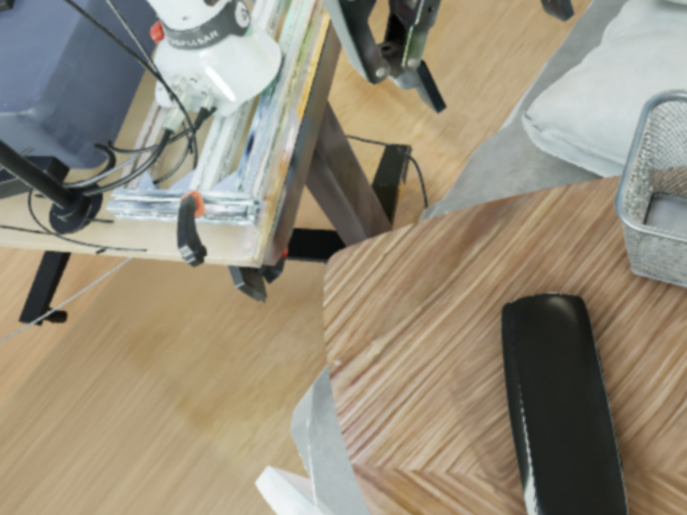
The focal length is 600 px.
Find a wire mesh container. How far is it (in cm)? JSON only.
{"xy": [679, 230], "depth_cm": 44.2}
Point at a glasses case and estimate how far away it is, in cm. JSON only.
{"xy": [563, 426], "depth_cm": 38.1}
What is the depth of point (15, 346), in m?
1.936
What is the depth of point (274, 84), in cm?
96.3
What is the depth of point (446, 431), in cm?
43.8
